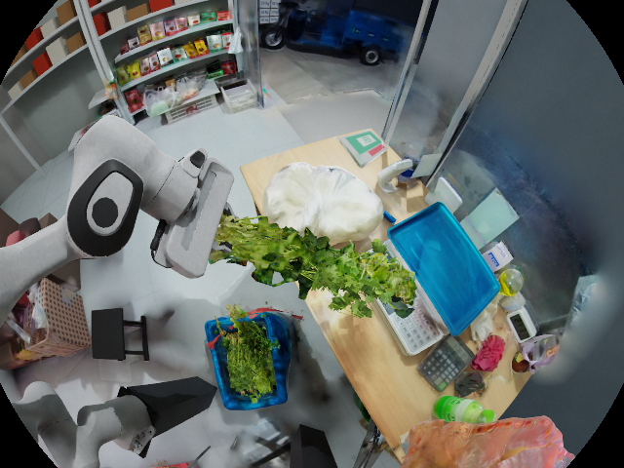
- Compute the depth of the pale green rectangular slab located at (x=492, y=218) in camera coordinates. I need it in m.
- 0.622 meters
- How far from the camera would you say the lilac plastic bag located at (x=541, y=353) is in m?
- 0.427 meters
- From the camera, how far is point (x=315, y=446) in m?
- 0.749 meters
- So how far away from us is the black calculator located at (x=445, y=355) in this picture in m?
- 0.535 meters
- which one closer to camera, the blue plastic tray located at (x=452, y=282) or point (x=366, y=160)?
- The blue plastic tray located at (x=452, y=282)
- quick check: point (x=261, y=400) or point (x=331, y=287) closer to cam?
- Point (x=331, y=287)
